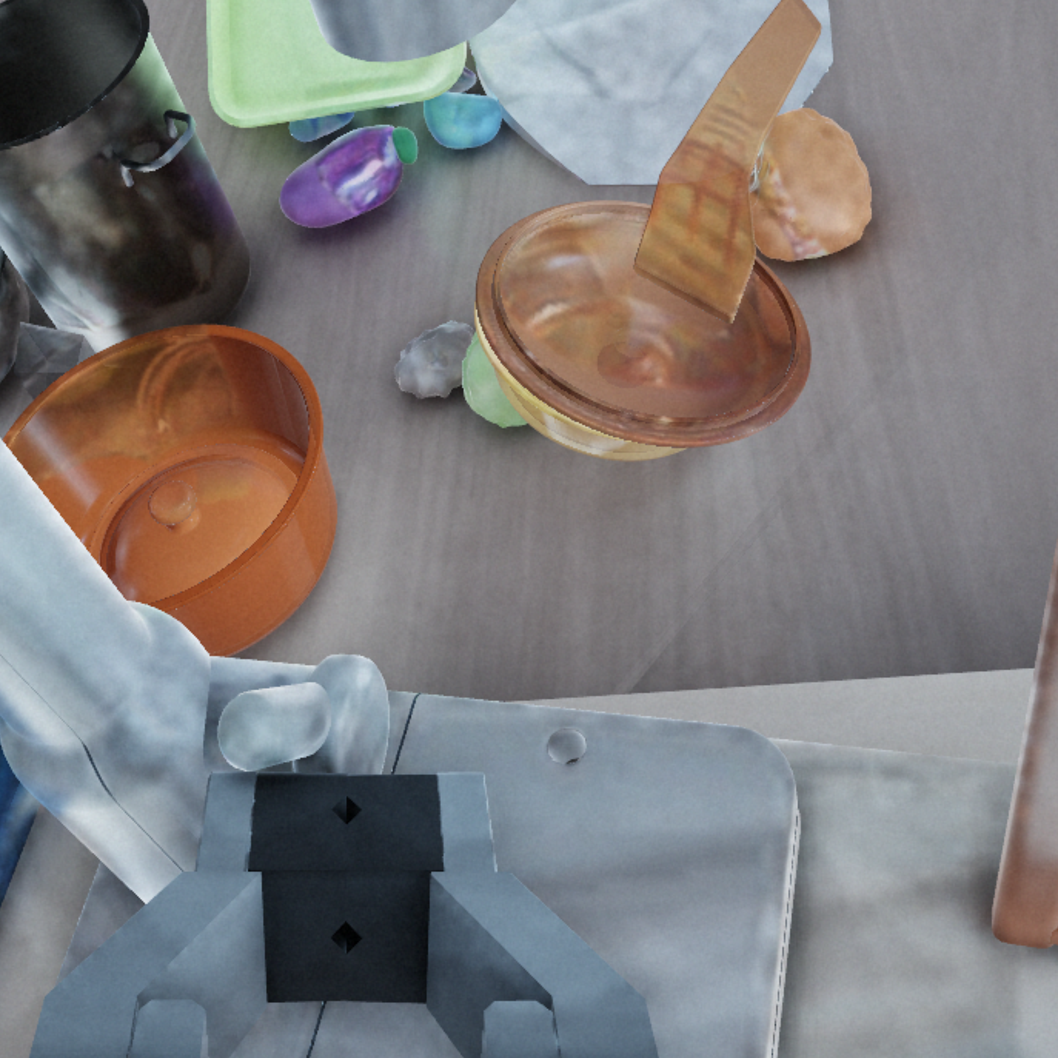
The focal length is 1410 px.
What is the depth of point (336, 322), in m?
0.424
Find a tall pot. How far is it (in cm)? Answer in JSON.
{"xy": [157, 231], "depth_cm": 39.8}
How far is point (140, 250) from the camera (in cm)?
39.9
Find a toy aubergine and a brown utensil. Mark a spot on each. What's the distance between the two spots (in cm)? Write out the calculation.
Toy aubergine: at (365, 176), depth: about 43.1 cm
Brown utensil: at (689, 222), depth: about 34.1 cm
Gap in the image plane: about 8.5 cm
Depth gap = 43.1 - 34.1 = 9.0 cm
Total distance = sqrt(gap in the image plane^2 + depth gap^2) = sqrt(8.5^2 + 9.0^2) = 12.4 cm
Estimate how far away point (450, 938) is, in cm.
13.3
